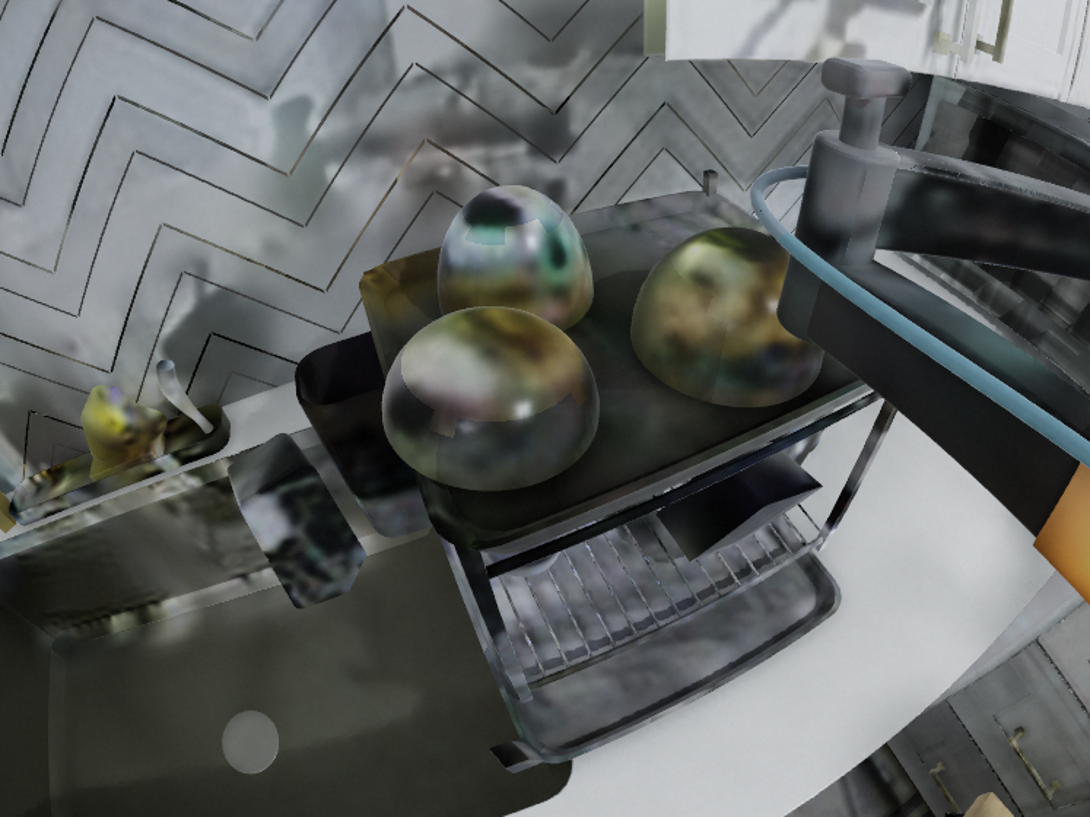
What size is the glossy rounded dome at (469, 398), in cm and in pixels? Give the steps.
True size ≈ 9.6 cm
Edge pixels: (382, 398), (599, 398)
Size in pixels = 599 - 382 = 217 px
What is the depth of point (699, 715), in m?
0.36
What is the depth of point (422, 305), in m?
0.34
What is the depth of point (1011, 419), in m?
0.08
